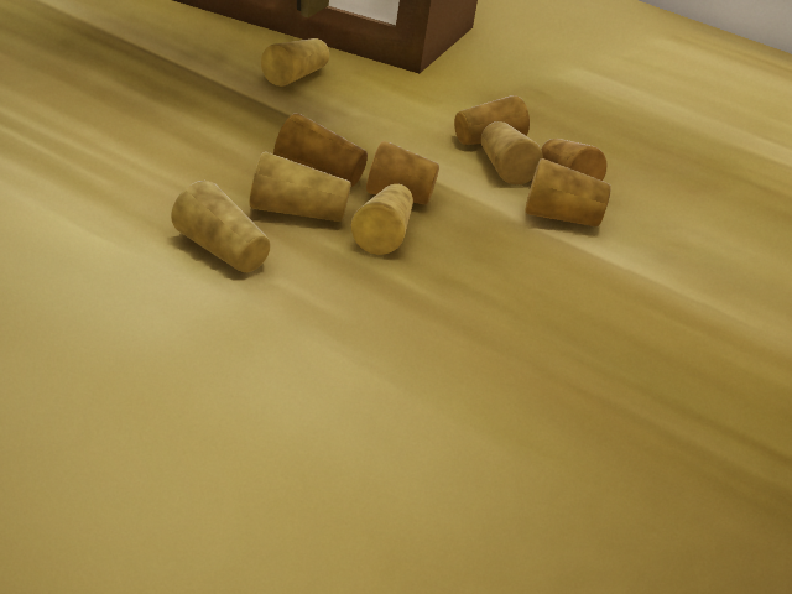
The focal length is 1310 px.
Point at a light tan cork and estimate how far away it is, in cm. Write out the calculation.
Position in the image: (277, 72)
Edges: (286, 42), (303, 76)
Apparent size = √((303 - 286)² + (76 - 42)²) = 38 px
Physical size ≈ 1.8 cm
Distance = focal length × physical size / apparent size = 1310 × 1.8 / 38 = 62.1 cm
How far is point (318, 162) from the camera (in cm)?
53.6
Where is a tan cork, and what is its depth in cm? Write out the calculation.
Position in the image: (197, 204)
Edges: (182, 192), (257, 267)
Apparent size = √((257 - 182)² + (267 - 192)²) = 106 px
Physical size ≈ 4.0 cm
Distance = focal length × physical size / apparent size = 1310 × 4.0 / 106 = 49.4 cm
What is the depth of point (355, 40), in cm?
65.8
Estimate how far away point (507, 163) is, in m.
0.557
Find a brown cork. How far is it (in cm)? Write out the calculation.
Position in the image: (472, 128)
Edges: (454, 126), (528, 114)
Apparent size = √((528 - 454)² + (126 - 114)²) = 75 px
Physical size ≈ 3.4 cm
Distance = focal length × physical size / apparent size = 1310 × 3.4 / 75 = 59.4 cm
